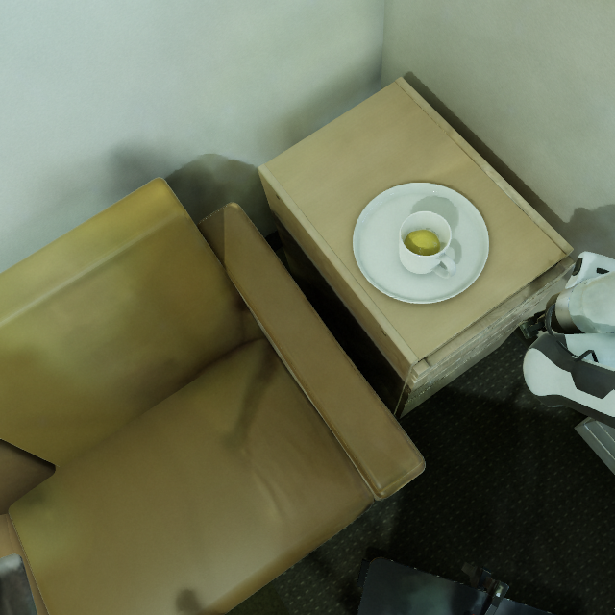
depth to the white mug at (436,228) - 99.7 cm
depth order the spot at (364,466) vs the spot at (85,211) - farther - the spot at (85,211)
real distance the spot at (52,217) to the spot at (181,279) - 36.0 cm
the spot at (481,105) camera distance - 117.9 cm
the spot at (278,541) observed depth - 115.9 cm
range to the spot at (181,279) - 108.6 cm
